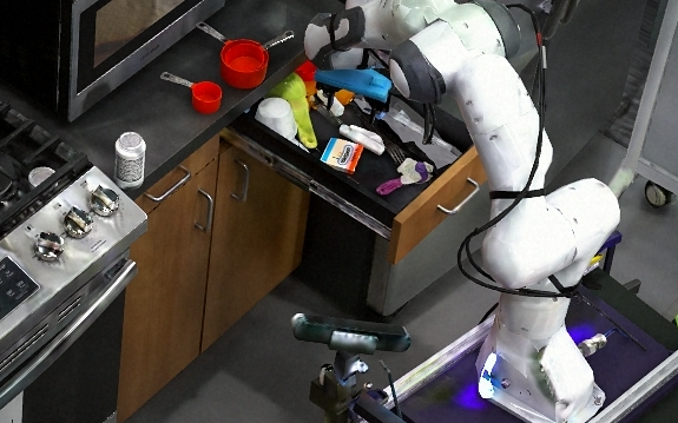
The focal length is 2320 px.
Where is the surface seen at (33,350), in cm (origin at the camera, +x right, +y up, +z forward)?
(-52.4, -23.9, 397.3)

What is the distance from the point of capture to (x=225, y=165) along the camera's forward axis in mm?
4438

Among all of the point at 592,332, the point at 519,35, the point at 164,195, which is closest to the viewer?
the point at 519,35

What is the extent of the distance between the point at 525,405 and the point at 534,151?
1.569 feet

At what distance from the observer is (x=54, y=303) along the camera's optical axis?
151.94 inches

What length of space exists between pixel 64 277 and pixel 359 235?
1111mm

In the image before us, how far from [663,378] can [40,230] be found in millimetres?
1074

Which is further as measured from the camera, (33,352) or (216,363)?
(216,363)

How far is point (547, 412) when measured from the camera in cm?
378.5

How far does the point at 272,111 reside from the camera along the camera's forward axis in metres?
4.35

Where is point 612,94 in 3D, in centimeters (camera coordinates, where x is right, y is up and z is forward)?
(63.5, 27.1, 537.6)

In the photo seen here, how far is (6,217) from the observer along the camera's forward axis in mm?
3870

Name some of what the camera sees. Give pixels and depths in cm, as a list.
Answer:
- white bottle [135, 145]: 401.4 cm
- stove grate [21, 121]: 404.8 cm
- small red measuring cup [209, 91]: 425.4 cm

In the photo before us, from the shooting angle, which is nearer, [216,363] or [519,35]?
[519,35]

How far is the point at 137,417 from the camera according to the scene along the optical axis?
4.81 metres

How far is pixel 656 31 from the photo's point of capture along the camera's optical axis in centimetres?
571.8

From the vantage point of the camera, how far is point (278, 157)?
432.7 centimetres

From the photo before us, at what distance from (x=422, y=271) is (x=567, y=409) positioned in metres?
1.22
